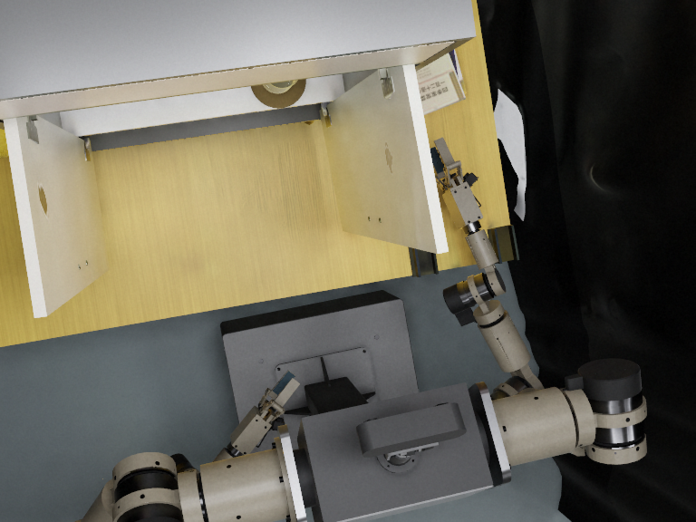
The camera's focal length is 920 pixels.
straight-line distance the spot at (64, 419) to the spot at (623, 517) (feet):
5.2
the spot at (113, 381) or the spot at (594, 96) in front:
spot at (594, 96)
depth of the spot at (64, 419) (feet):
8.7
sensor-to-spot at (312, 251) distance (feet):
6.5
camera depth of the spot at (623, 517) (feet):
8.1
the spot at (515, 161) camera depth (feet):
8.7
